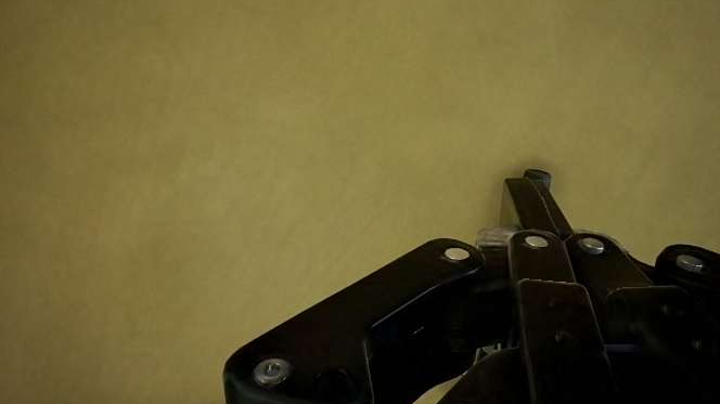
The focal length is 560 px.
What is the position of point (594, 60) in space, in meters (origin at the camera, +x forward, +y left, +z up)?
(0.247, -0.106, 0.064)

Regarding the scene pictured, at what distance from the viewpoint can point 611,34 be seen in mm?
243

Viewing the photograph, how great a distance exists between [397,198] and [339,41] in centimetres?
8.0

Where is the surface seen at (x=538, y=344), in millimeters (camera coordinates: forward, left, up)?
(82, -26, -21)

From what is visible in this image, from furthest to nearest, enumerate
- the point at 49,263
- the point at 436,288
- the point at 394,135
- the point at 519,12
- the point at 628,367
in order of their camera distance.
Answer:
the point at 49,263, the point at 394,135, the point at 519,12, the point at 436,288, the point at 628,367

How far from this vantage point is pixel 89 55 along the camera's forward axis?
0.265m

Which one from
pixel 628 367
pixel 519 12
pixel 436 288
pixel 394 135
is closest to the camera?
pixel 628 367

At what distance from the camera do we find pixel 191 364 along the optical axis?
32.1 cm

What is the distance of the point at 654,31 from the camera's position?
9.50 inches

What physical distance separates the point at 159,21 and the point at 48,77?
0.205 ft

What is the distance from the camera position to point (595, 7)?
240 millimetres

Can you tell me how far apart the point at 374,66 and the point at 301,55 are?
3.4cm

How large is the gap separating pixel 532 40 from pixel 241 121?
0.140 meters

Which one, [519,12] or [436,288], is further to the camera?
[519,12]

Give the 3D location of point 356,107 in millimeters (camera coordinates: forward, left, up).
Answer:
(263, 2, 44)

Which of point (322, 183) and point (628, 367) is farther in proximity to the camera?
point (322, 183)

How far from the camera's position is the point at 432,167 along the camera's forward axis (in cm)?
27.1

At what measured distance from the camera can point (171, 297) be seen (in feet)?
1.007

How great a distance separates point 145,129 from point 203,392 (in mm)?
154

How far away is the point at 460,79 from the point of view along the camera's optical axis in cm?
25.5

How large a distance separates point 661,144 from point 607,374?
21.7cm

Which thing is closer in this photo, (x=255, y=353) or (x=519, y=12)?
(x=255, y=353)

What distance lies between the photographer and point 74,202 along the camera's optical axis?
0.957ft
